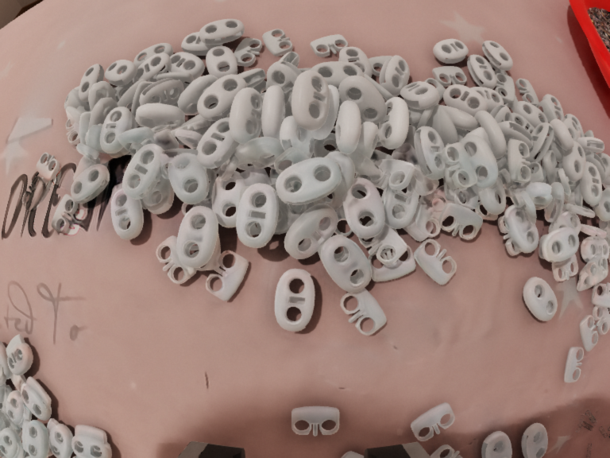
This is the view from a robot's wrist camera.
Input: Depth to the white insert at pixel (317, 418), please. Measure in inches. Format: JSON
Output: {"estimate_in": 3.9}
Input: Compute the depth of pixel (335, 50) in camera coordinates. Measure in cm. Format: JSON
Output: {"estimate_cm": 13.3}
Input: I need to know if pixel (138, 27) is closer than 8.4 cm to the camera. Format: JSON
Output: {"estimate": false}
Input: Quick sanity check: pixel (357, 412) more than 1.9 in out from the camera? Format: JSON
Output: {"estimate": true}
